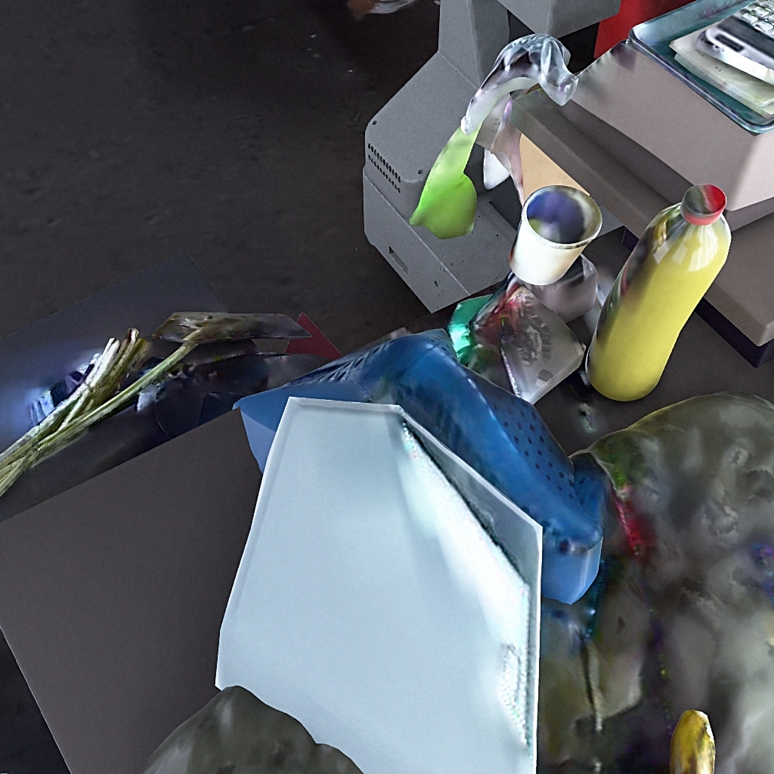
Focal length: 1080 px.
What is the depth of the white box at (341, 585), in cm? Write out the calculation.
Actual span ≈ 27.0 cm
Edge pixels: (235, 577), (540, 602)
Span in pixels = √((540 - 235)² + (602 - 577)²) = 306 px
Depth = focal length × actual span / span in pixels = 1080 × 27.0 / 306 = 95.3 cm
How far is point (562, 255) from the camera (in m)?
1.181
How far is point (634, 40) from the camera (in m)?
1.167
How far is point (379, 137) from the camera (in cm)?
229.8
